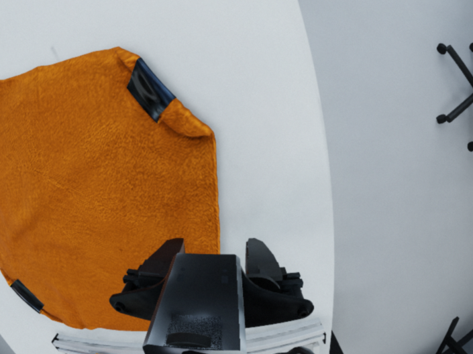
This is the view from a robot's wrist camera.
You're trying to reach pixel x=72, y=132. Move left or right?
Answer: left
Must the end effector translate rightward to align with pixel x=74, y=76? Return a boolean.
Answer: false
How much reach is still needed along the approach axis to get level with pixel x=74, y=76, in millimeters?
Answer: 30 mm
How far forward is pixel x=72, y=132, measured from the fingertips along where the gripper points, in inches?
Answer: 1 in
